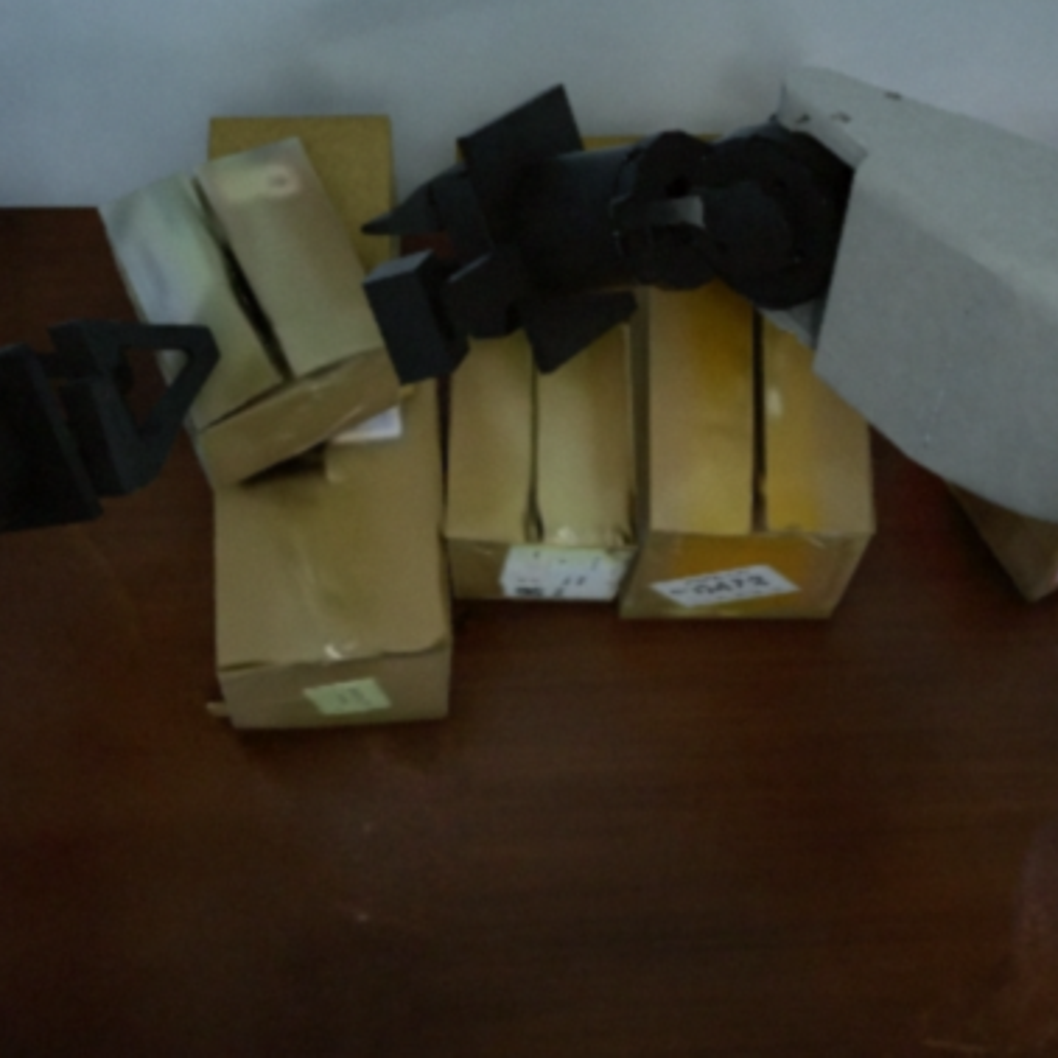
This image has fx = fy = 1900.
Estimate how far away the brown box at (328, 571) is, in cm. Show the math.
Physical size ≈ 13.4 cm
Opposite edges: (328, 440), (328, 727)
Size in pixels = 727 - 440 = 287 px
Distance from the camera = focal length × physical size / size in pixels = 1900 × 13.4 / 287 = 88.7 cm
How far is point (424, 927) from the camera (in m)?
0.841
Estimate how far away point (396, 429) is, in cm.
84.1
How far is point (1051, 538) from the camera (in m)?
0.866
